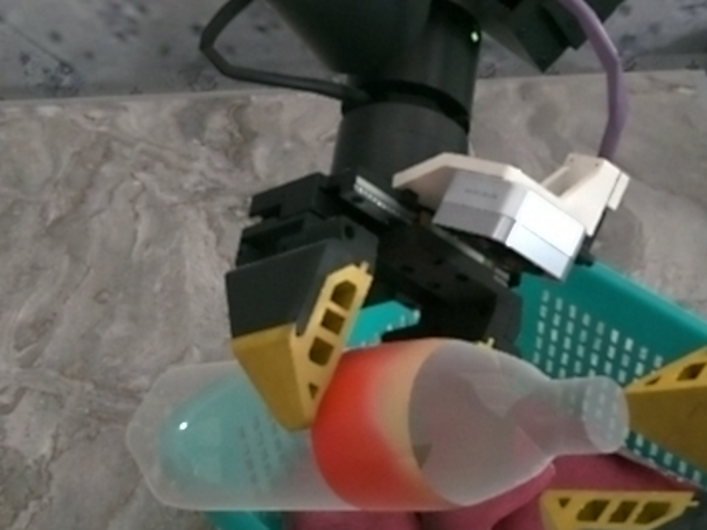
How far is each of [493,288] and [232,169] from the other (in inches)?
20.22

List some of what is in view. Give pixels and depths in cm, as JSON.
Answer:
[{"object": "clear bottle", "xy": [474, 420], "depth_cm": 54.2}]

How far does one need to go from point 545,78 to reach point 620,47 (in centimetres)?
10.8

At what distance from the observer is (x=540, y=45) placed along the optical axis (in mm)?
663

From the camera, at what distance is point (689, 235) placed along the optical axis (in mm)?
1052

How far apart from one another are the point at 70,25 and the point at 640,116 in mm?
459

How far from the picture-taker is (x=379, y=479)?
1.869 ft

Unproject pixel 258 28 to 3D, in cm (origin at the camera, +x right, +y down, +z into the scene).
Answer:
(-7.7, -19.2, 125.7)

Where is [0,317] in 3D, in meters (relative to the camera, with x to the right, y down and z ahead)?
(-0.227, 0.034, 1.005)

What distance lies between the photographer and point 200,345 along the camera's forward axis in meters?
0.980

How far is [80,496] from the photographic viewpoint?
2.910ft

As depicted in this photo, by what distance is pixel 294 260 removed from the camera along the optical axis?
1.938ft

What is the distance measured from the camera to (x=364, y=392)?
1.875 feet

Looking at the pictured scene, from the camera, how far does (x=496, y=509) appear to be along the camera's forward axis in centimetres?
77.4
